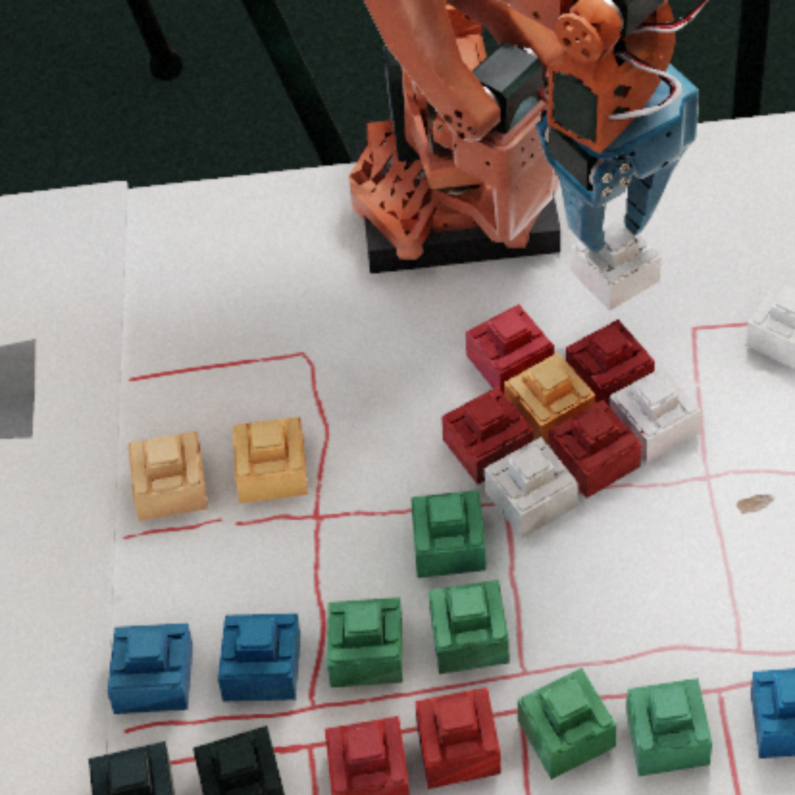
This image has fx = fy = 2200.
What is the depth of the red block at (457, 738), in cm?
92.5
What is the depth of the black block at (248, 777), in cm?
89.1
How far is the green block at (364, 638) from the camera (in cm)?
93.6
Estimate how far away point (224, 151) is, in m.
2.21
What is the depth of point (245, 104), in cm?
225.1
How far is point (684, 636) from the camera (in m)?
1.00
